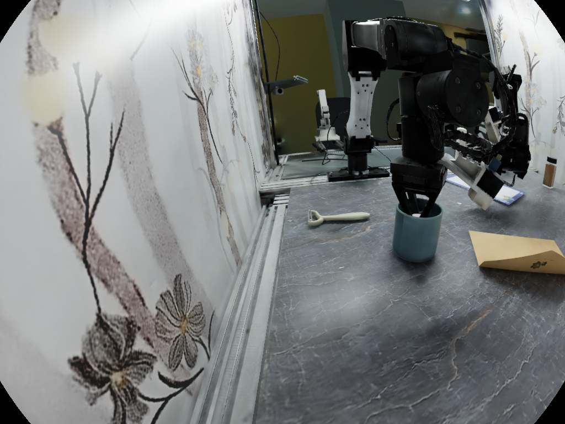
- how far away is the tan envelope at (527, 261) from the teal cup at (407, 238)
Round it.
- 20cm.
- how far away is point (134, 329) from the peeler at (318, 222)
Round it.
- 36cm.
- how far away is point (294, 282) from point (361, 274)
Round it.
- 9cm.
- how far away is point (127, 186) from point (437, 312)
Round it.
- 34cm.
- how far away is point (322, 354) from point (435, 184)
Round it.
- 23cm.
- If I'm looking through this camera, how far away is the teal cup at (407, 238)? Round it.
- 28cm.
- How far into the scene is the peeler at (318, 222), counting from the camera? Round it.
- 44cm.
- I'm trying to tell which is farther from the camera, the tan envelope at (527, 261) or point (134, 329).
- The tan envelope at (527, 261).
